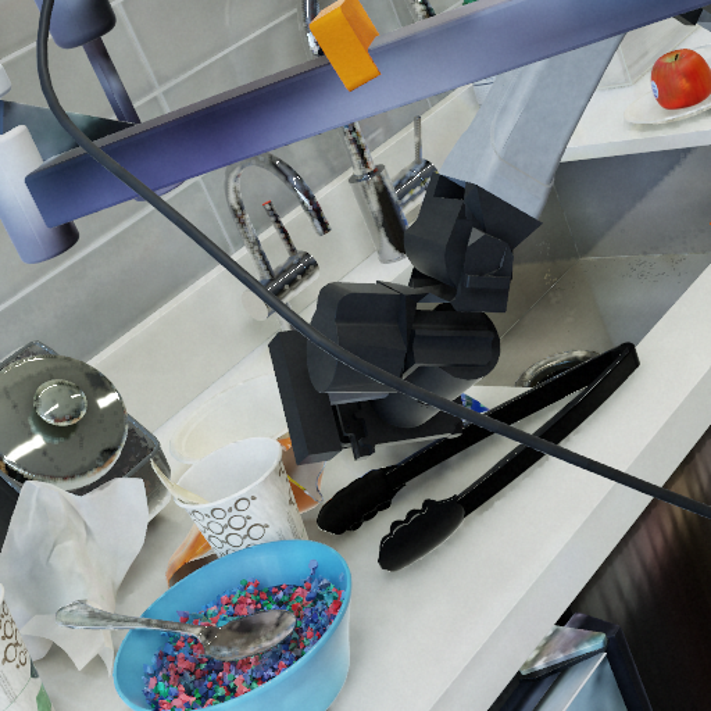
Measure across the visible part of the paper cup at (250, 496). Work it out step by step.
Physical size: about 7.8 cm
Opposite edges: (188, 514), (289, 485)
Apparent size = sqrt((289 - 188)^2 + (514 - 485)^2) = 105 px
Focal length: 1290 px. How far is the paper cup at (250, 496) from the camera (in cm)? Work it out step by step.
Depth = focal length * physical size / apparent size = 1290 * 7.8 / 105 = 95.8 cm
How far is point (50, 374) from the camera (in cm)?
110.5
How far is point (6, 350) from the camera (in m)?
1.281
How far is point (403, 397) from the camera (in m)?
0.899
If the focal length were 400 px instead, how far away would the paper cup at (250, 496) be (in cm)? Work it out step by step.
Depth = focal length * physical size / apparent size = 400 * 7.8 / 105 = 29.7 cm
